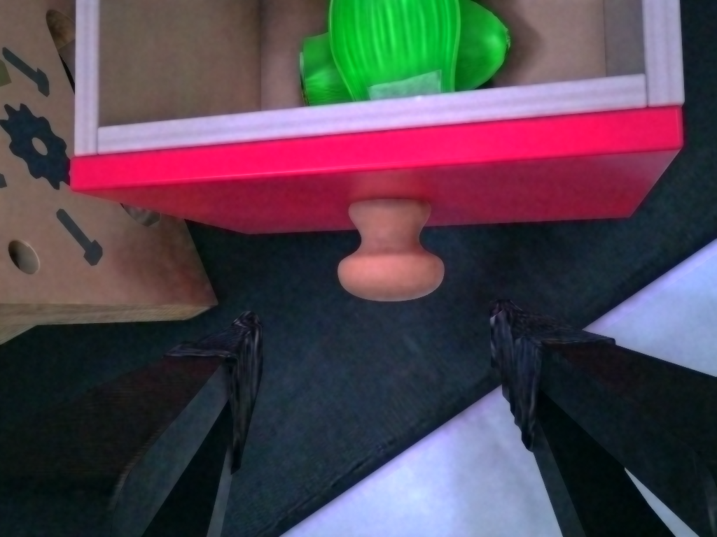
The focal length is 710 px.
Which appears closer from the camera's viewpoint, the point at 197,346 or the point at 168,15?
the point at 197,346

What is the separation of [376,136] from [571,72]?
0.309 ft

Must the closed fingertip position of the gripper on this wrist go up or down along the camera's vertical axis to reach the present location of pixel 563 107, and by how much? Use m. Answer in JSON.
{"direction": "up", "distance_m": 0.038}

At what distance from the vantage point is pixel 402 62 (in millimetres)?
186

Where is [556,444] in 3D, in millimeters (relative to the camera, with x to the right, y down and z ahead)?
(34, 31, 124)

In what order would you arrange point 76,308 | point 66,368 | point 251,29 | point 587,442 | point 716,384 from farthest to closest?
point 66,368, point 251,29, point 76,308, point 587,442, point 716,384

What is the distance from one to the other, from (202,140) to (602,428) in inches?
3.42

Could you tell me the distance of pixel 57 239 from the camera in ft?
0.557

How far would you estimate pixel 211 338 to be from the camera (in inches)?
5.27

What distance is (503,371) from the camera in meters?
0.143

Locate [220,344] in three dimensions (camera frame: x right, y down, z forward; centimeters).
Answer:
(-2.5, 1.4, 12.9)

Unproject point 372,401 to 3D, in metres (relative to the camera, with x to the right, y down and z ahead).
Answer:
(0.004, 0.041, 0.220)

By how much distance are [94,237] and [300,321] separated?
0.071 metres

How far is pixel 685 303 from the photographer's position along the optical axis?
190 millimetres

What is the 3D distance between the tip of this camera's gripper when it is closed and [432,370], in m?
0.070

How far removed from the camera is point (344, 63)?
0.184m

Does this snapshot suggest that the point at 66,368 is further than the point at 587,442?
Yes

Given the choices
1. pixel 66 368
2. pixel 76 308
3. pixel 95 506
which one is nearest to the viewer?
pixel 95 506

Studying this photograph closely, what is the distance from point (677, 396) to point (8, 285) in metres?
0.127

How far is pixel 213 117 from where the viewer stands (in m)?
0.135

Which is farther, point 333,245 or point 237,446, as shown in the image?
point 333,245

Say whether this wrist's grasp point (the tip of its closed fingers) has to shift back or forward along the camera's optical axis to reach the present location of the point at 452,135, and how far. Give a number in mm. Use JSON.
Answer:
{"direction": "back", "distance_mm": 29}

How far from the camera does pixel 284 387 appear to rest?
22.8cm

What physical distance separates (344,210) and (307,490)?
9.8cm

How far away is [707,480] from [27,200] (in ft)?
0.494

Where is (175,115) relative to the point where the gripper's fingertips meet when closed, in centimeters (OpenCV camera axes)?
(-4.8, -4.8, 2.1)

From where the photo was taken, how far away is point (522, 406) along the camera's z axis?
133 millimetres
